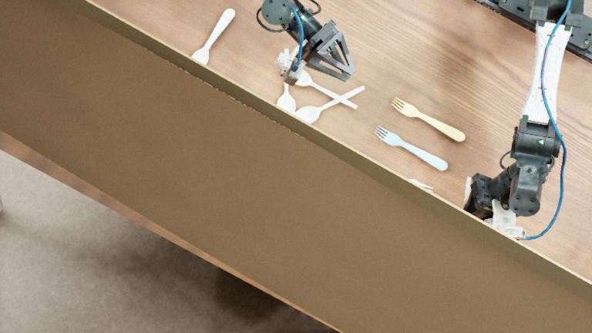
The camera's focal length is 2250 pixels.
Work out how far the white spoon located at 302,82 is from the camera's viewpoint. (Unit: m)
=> Around 4.45 m.
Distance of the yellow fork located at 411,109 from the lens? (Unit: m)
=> Maybe 4.43 m.
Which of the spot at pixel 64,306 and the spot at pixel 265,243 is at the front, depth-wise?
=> It's the spot at pixel 265,243.
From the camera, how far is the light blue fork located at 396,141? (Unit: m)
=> 4.40 m.
